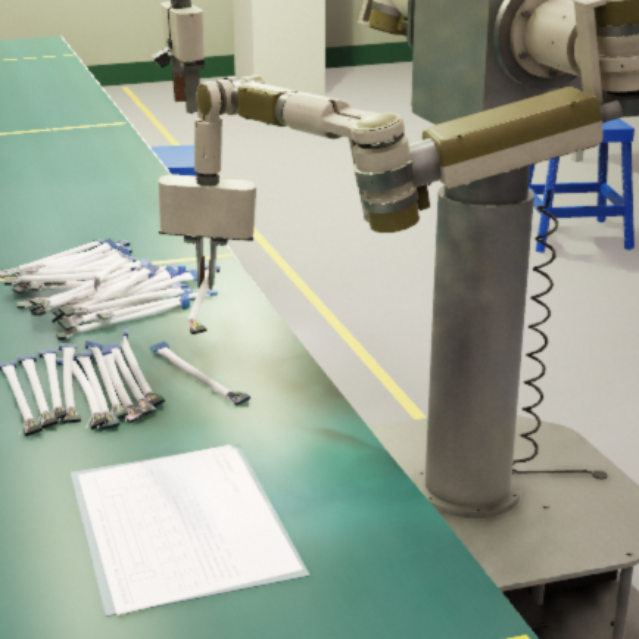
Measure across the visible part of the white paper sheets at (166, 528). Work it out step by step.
Physical size ≈ 22.6 cm
Edge pixels: (88, 544), (273, 507)
Size in the image = √((273 - 88)² + (544 - 507)²) = 189 px
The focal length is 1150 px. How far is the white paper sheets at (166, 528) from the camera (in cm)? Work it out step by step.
Depth = focal length · physical size / size in the image = 1150 · 22.6 / 189 = 137.5 cm
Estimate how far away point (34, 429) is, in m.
1.579
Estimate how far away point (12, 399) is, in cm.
168.4
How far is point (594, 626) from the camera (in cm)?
208.2
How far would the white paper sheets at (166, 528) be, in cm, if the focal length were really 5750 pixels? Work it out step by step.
Depth = focal length · physical size / size in the image = 5750 · 22.6 / 189 = 687.6 cm
